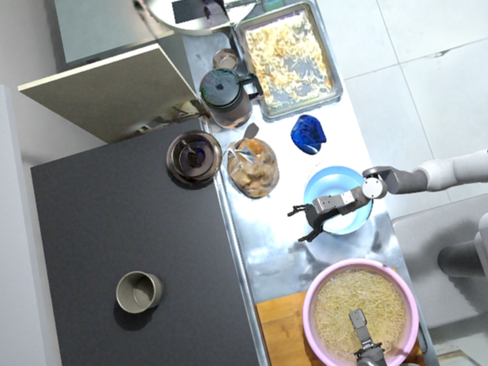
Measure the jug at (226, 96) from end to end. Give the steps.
True size ≈ 19.3 cm
Edges: (208, 108), (258, 78)
Apparent size = √((258 - 208)² + (108 - 78)²) = 58 px
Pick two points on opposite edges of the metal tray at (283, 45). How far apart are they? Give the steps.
True size ≈ 39.6 cm
Edges: (272, 10), (304, 108)
Apparent size = √((304 - 272)² + (108 - 10)²) = 103 px
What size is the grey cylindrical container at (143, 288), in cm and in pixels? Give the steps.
True size ≈ 15.9 cm
Edges: (116, 292), (164, 292)
Apparent size = 164 - 116 = 48 px
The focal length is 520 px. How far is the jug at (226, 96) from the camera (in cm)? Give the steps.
Depth = focal length · true size / apparent size = 520 · 19.3 / 58 = 173.0 cm
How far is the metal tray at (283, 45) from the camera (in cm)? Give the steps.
Depth = focal length · true size / apparent size = 520 · 39.6 / 103 = 199.9 cm
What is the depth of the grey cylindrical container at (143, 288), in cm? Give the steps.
Depth = focal length · true size / apparent size = 520 · 15.9 / 48 = 172.2 cm
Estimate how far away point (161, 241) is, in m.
1.79
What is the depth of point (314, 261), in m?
1.76
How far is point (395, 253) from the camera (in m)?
1.74
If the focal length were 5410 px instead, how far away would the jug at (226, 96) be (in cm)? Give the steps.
Depth = focal length · true size / apparent size = 5410 · 19.3 / 58 = 1800.2 cm
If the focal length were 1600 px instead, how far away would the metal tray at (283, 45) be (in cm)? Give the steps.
Depth = focal length · true size / apparent size = 1600 · 39.6 / 103 = 615.1 cm
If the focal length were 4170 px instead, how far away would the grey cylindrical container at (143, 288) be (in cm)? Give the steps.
Depth = focal length · true size / apparent size = 4170 · 15.9 / 48 = 1381.3 cm
